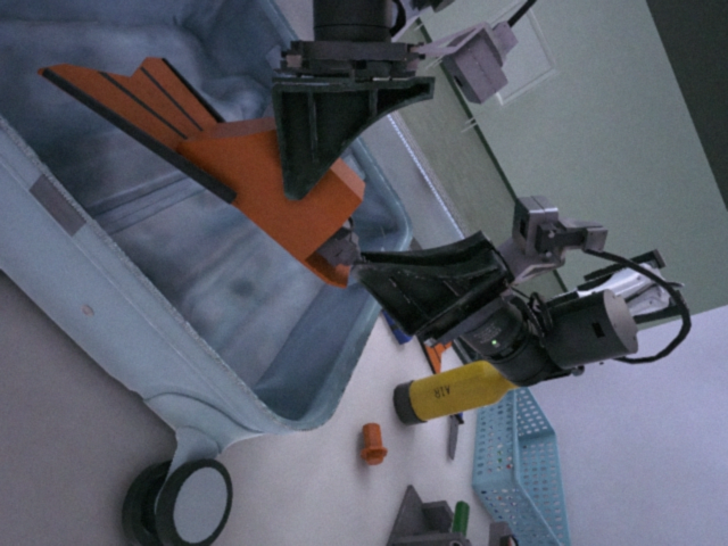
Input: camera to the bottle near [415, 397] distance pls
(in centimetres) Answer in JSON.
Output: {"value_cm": 57.7}
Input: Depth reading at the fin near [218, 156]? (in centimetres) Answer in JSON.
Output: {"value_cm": 29.0}
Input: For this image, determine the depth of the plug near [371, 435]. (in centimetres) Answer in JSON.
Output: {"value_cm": 49.5}
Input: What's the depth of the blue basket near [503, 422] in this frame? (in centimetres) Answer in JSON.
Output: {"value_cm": 75.3}
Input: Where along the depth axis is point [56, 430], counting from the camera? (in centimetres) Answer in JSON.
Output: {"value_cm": 26.7}
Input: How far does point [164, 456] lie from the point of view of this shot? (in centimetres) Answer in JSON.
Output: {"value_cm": 31.4}
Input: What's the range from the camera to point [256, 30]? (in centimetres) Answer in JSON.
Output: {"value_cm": 53.3}
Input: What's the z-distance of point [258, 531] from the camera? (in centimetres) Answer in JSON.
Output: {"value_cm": 35.1}
